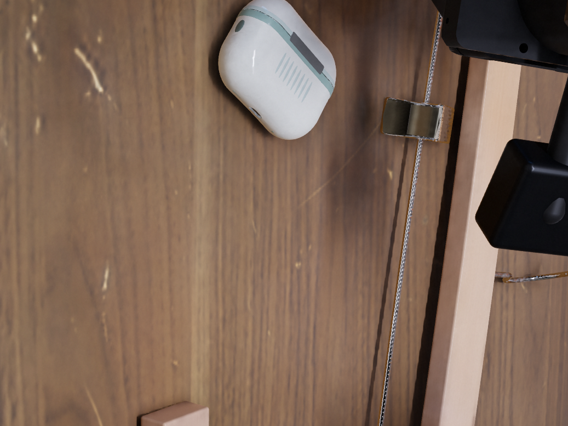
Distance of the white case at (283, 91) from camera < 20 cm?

No.

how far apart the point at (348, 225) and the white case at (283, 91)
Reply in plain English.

Somewhere around 10.1 cm.

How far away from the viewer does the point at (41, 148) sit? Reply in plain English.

The depth is 54.1 cm.

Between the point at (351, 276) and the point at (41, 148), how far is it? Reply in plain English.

I'd say 19.9 cm.

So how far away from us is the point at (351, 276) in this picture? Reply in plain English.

Somewhere near 68.8 cm.

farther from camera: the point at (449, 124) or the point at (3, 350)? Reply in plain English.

The point at (449, 124) lies farther out.

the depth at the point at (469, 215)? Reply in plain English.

The point at (469, 215) sits about 71.8 cm away.

